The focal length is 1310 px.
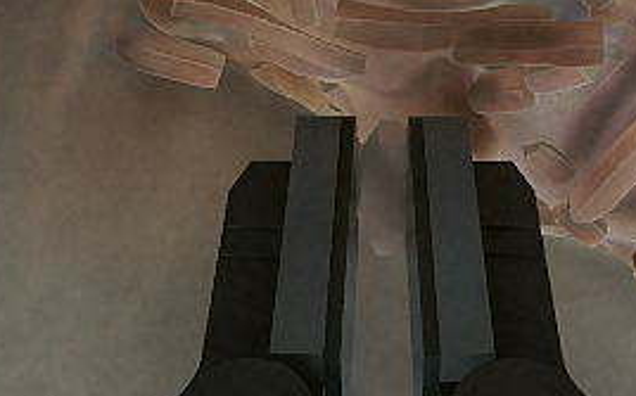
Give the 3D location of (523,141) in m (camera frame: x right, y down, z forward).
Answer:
(0.027, -0.007, 0.167)

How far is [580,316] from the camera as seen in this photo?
216mm

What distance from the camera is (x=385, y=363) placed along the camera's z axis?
0.206 m

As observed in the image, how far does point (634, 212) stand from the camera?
0.178 meters

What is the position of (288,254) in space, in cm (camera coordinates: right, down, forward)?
(-0.3, 0.6, 13.1)

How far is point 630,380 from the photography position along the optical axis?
0.713 feet

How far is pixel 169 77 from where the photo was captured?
170 mm

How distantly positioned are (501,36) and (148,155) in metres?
0.061

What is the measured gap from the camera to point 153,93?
0.177 meters

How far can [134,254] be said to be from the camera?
0.587 feet

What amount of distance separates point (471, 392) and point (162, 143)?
76 millimetres

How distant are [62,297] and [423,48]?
2.29 inches

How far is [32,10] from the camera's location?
15.8 centimetres
